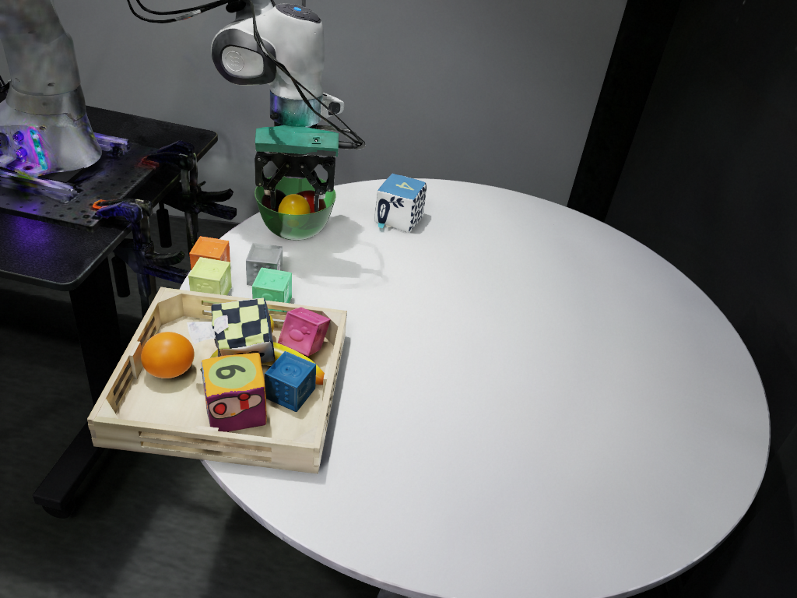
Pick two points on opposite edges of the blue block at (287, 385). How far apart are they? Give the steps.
True size: about 7.5 cm
Endpoints: (279, 404), (300, 357)
Apparent size = sqrt((300 - 279)^2 + (404 - 357)^2) = 51 px
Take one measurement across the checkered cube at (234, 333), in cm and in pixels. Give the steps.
True size: about 11.1 cm
Endpoints: (191, 339), (271, 329)
Apparent size = sqrt((271 - 191)^2 + (339 - 329)^2) = 81 px
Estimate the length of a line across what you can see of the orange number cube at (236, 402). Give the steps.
True size: about 10.4 cm
Endpoints: (230, 355), (240, 429)
Apparent size = sqrt((240 - 230)^2 + (429 - 355)^2) = 75 px
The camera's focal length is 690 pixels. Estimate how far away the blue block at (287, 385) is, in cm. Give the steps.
Distance from the camera = focal length * true size / apparent size = 690 * 7.5 / 51 = 101.5 cm
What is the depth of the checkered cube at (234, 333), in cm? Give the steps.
Distance from the camera = focal length * true size / apparent size = 690 * 11.1 / 81 = 94.6 cm
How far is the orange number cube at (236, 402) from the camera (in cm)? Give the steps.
Distance from the camera = focal length * true size / apparent size = 690 * 10.4 / 75 = 95.7 cm
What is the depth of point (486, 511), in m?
0.91
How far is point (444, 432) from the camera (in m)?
1.01
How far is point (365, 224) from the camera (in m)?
1.42
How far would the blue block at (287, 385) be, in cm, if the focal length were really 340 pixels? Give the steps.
Distance from the camera = focal length * true size / apparent size = 340 * 7.5 / 51 = 50.0 cm
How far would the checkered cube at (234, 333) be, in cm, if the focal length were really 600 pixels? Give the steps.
Distance from the camera = focal length * true size / apparent size = 600 * 11.1 / 81 = 82.2 cm
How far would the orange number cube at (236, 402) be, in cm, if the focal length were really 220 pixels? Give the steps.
Distance from the camera = focal length * true size / apparent size = 220 * 10.4 / 75 = 30.5 cm
